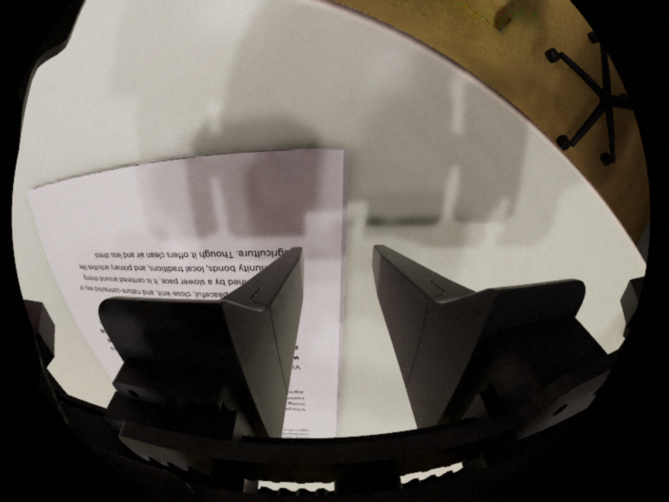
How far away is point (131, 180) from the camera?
0.363ft

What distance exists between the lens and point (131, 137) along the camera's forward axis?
0.348 feet

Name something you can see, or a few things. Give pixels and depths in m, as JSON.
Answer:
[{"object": "white sheet", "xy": [345, 211], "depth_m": 0.128}]

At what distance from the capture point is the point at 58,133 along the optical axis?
97 millimetres

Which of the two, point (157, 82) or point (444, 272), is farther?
point (444, 272)

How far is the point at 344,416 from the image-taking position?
21.4cm

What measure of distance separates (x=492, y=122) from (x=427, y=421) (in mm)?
131

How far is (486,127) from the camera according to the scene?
0.114 meters

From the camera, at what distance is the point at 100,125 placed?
3.95 inches

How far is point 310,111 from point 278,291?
80 mm

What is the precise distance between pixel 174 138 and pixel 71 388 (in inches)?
14.01

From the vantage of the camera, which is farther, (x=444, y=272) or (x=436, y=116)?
(x=444, y=272)

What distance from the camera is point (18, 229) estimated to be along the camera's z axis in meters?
0.118

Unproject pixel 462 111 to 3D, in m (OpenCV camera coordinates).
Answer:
(0.060, -0.065, 0.111)

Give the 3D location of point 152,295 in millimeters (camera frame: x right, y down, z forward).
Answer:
(-108, 26, 142)

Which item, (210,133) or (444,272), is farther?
(444,272)

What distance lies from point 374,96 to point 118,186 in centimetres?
13.2

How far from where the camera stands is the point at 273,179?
0.384 ft
